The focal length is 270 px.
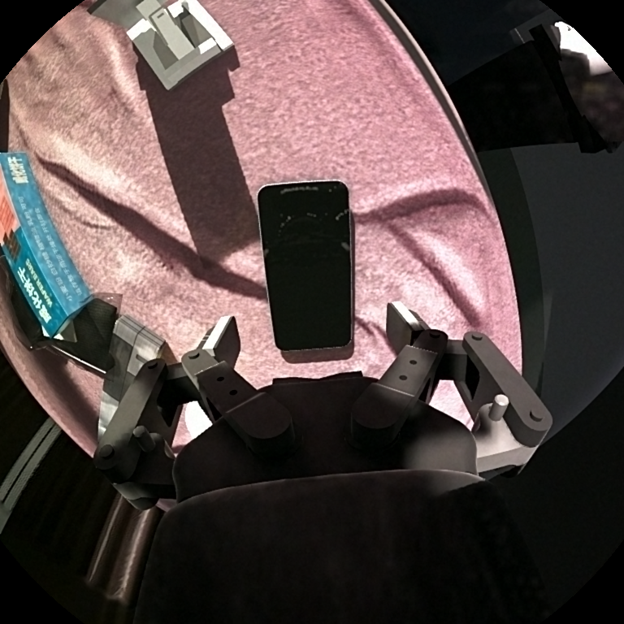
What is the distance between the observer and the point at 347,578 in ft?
0.05

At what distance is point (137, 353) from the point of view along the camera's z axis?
22.9 cm

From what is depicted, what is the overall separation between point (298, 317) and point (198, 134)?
0.18 metres

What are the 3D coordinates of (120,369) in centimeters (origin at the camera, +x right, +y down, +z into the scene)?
(-21.2, 6.4, 23.7)

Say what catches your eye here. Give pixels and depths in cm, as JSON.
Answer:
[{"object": "smartphone", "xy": [324, 263], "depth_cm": 21.2}, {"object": "white phone stand", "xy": [178, 50], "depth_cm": 11.7}]

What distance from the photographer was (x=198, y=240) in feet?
0.68

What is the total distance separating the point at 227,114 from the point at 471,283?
26.9cm

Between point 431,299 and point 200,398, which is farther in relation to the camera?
point 431,299

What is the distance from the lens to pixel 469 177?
0.626ft

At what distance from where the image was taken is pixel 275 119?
0.562 feet

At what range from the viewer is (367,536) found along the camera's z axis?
0.02 m

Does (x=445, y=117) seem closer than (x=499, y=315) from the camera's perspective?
Yes

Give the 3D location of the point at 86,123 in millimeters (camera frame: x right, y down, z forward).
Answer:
(-222, -186, 145)

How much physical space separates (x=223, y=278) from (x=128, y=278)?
102 mm

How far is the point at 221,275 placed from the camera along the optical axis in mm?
221

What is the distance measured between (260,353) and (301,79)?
0.25 m

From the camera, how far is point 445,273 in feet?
0.74

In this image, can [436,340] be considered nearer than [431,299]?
Yes
